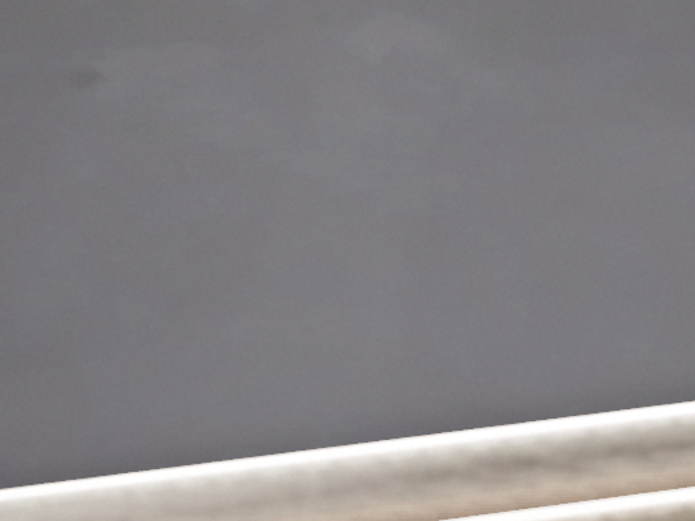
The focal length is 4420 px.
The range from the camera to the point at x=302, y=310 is 570 mm.
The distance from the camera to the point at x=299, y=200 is 589 mm.
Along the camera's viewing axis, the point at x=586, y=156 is 597 mm out.
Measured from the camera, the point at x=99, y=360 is 562 mm away.
